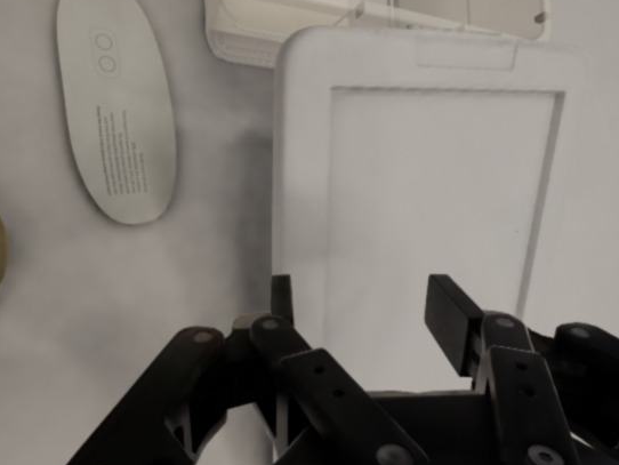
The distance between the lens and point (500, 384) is 9 cm.
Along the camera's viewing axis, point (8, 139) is 24 cm out.
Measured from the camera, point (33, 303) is 24 cm away.
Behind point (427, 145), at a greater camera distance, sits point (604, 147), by 24 cm.
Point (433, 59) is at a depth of 22 cm.
